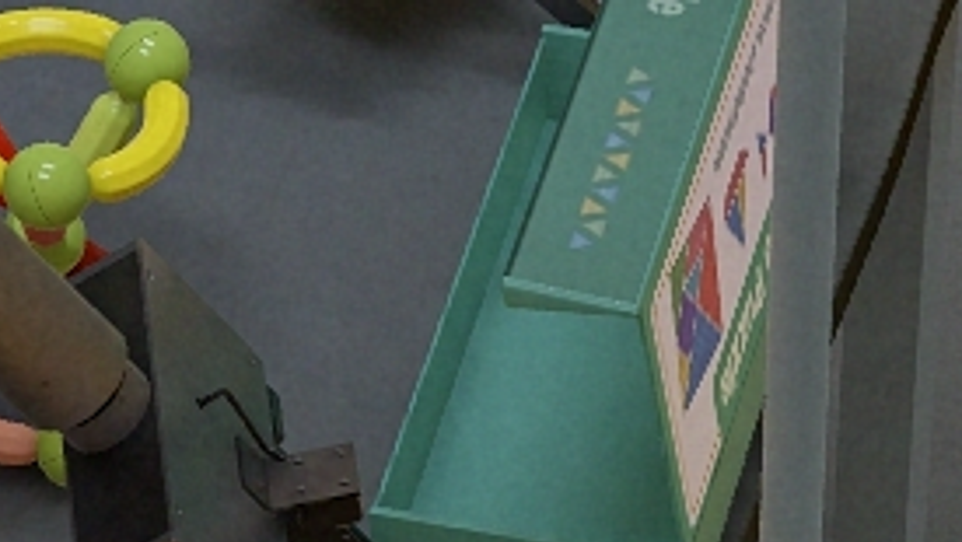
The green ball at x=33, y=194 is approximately 0.03 metres in width.
